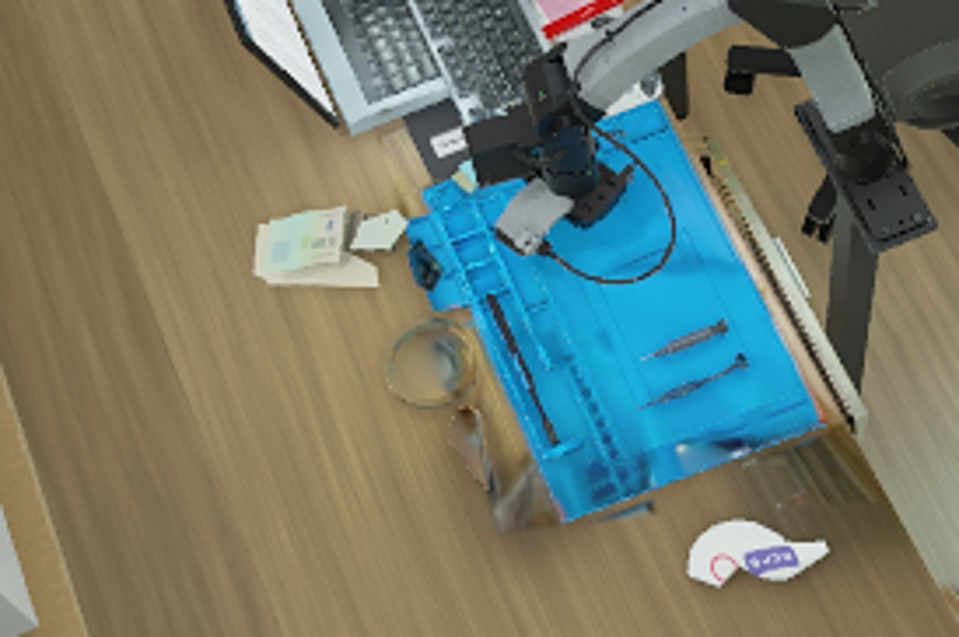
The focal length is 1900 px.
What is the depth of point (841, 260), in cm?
234.4
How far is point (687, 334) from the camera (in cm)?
209.5
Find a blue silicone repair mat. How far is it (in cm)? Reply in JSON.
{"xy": [593, 348], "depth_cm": 209.4}
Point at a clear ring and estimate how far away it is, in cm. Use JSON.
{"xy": [435, 362], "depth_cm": 209.6}
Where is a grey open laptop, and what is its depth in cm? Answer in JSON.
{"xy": [348, 43], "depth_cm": 224.2}
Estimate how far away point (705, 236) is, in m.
2.145
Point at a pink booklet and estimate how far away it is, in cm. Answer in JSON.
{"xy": [554, 5], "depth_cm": 227.2}
